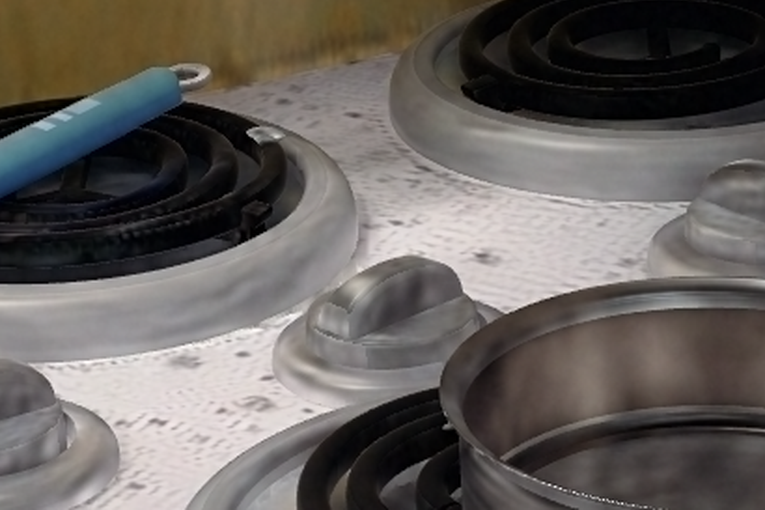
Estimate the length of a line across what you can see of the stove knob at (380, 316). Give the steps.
True size ≈ 3.6 cm
Endpoints: (306, 332), (471, 298)
Apparent size = √((471 - 306)² + (332 - 298)²) = 168 px
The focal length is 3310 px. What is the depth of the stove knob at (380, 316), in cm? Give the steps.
Distance from the camera = focal length × true size / apparent size = 3310 × 3.6 / 168 = 70.9 cm
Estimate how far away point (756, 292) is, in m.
0.608
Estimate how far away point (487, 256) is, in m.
0.753
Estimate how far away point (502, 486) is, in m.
0.549
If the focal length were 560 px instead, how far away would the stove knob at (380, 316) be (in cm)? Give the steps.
Distance from the camera = focal length × true size / apparent size = 560 × 3.6 / 168 = 12.0 cm
